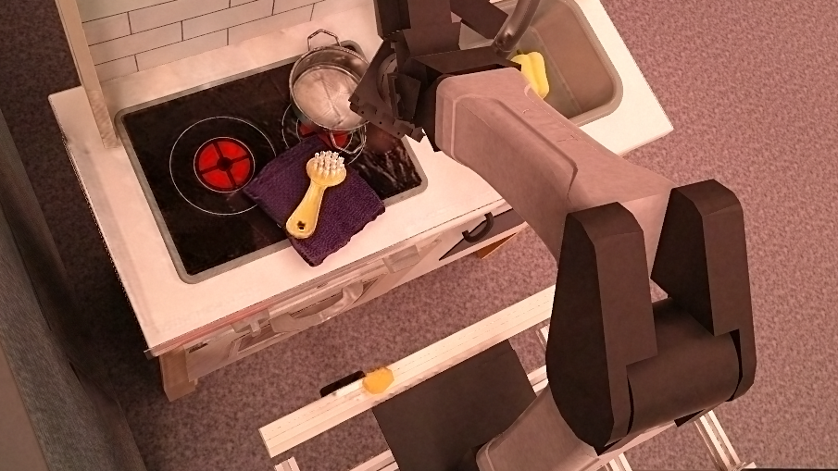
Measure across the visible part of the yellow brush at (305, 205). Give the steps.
Physical span ≈ 9.6 cm
Opposite edges: (289, 234), (336, 152)
Span in the image = √((336 − 289)² + (234 − 152)²) = 95 px
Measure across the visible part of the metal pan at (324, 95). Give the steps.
Physical span ≈ 10.0 cm
Opposite edges: (308, 127), (361, 55)
Span in the image = √((361 − 308)² + (127 − 55)²) = 89 px
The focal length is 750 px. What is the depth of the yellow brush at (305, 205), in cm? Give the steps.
Depth = focal length × physical span ÷ span in the image = 750 × 9.6 ÷ 95 = 75.8 cm
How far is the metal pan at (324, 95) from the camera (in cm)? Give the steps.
Depth = focal length × physical span ÷ span in the image = 750 × 10.0 ÷ 89 = 84.3 cm
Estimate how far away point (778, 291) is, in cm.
166.6
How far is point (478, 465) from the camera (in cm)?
58.9
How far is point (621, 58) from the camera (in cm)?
93.8
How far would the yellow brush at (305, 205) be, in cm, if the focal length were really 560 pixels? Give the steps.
Depth = focal length × physical span ÷ span in the image = 560 × 9.6 ÷ 95 = 56.6 cm
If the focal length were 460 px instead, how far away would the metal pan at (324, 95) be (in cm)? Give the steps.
Depth = focal length × physical span ÷ span in the image = 460 × 10.0 ÷ 89 = 51.7 cm
